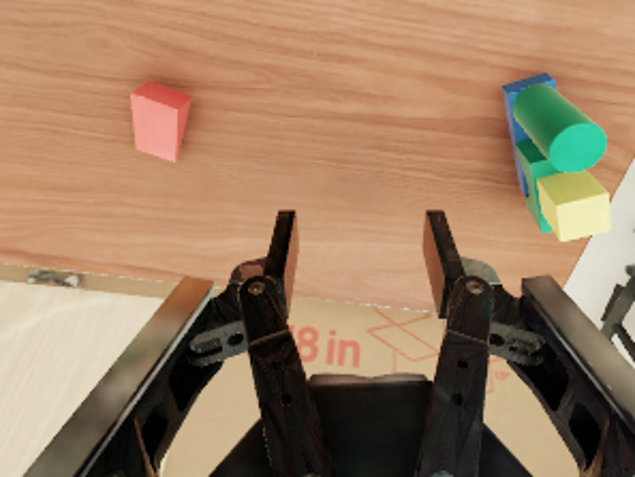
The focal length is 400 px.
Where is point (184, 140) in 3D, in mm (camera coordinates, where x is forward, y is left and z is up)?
(299, 95, 82)

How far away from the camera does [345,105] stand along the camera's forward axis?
0.266 m

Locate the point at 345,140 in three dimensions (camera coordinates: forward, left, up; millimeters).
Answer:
(284, -24, 80)

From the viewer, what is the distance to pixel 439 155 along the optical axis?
0.284 metres

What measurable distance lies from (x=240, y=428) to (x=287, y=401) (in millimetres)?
337

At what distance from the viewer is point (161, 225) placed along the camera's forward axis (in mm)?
358

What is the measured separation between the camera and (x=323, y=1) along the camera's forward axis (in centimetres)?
22.0

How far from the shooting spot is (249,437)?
0.343 ft

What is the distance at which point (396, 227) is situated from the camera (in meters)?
0.335

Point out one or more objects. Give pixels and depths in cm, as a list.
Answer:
- red wedge block (155, 120): 26.9 cm
- yellow box (586, 206): 21.6 cm
- green cylinder (539, 110): 20.7 cm

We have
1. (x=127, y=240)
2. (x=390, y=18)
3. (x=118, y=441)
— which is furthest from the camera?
(x=127, y=240)

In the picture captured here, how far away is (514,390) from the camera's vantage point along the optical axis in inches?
16.96

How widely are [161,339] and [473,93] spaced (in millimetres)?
236

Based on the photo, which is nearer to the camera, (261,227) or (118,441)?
(118,441)

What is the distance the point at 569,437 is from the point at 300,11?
0.238 meters

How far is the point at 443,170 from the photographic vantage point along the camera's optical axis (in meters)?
0.293

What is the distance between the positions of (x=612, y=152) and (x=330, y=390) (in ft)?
0.938

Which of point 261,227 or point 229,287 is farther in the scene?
point 261,227
